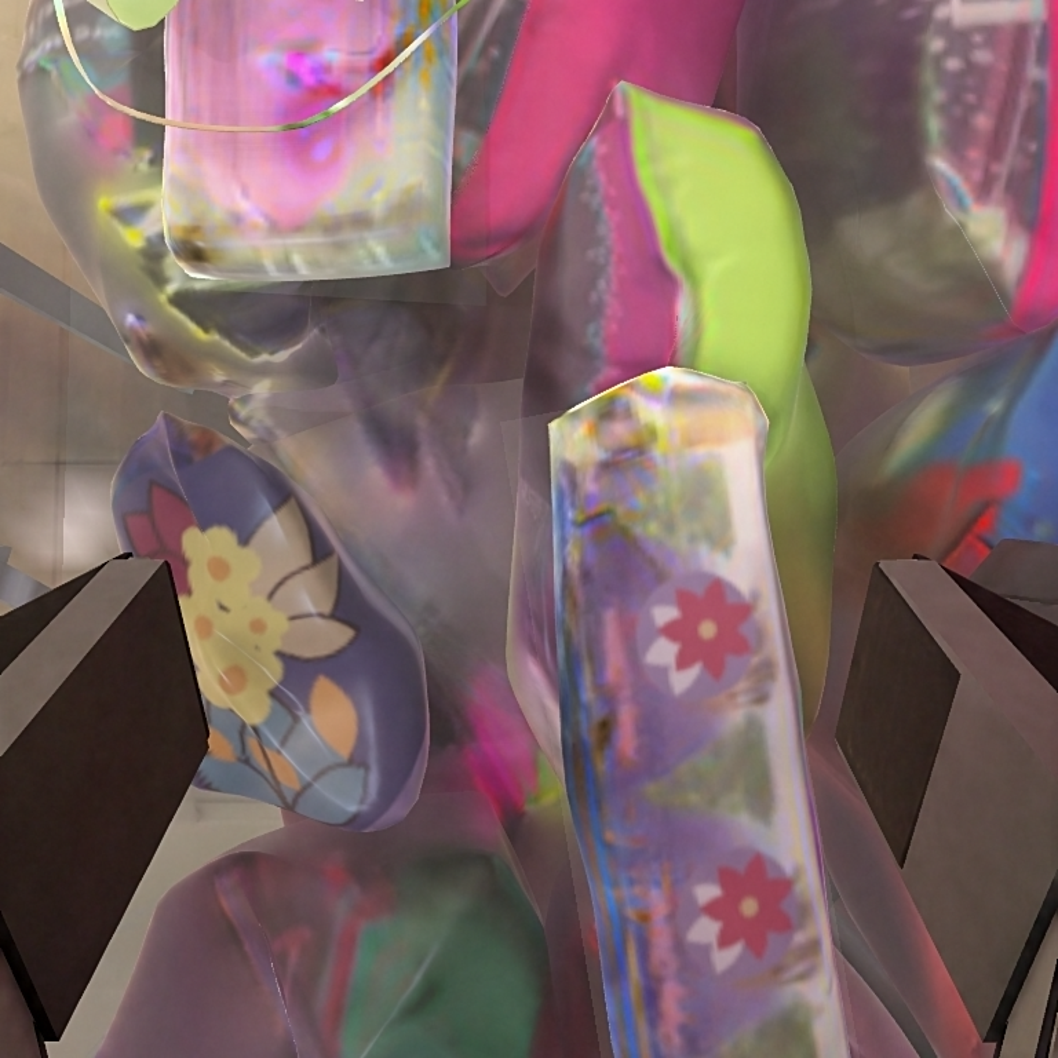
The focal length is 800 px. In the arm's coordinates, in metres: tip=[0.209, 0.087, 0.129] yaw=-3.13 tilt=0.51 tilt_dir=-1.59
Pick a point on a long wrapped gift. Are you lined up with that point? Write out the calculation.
Long wrapped gift: at (675, 918)
Where the gripper would land: (521, 590)
Offset right in the image: about 0.031 m
Offset up in the image: about -0.067 m
Image right, in the arm's axes = (cos(yaw), sin(yaw)) = (cos(-3.13), sin(-3.13)) = (-1.000, -0.012)
Image up, in the arm's axes = (-sin(yaw), cos(yaw)) = (0.012, -1.000)
Move = offset right * image right + offset up * image up = 0.031 * (-1.000, -0.012) + (-0.067) * (0.012, -1.000) = (-0.032, 0.067) m
Goal = tip + move = (0.209, 0.087) + (-0.032, 0.067) = (0.177, 0.154) m
Length of the move = sqrt((-0.032)^2 + 0.067^2) = 0.074 m
Lined up (within 0.02 m)? 0.074 >= 0.02, so no
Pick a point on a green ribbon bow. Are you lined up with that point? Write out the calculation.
Green ribbon bow: at (453, 10)
Where the gripper would land: (521, 590)
Offset right in the image: about -0.014 m
Offset up in the image: about 0.119 m
Image right, in the arm's axes = (cos(yaw), sin(yaw)) = (cos(-3.13), sin(-3.13)) = (-1.000, -0.012)
Image up, in the arm's axes = (-sin(yaw), cos(yaw)) = (0.012, -1.000)
Move = offset right * image right + offset up * image up = -0.014 * (-1.000, -0.012) + 0.119 * (0.012, -1.000) = (0.015, -0.119) m
Goal = tip + move = (0.209, 0.087) + (0.015, -0.119) = (0.224, -0.032) m
Length of the move = sqrt(0.015^2 + (-0.119)^2) = 0.120 m
Lined up (within 0.02 m)? 0.120 >= 0.02, so no
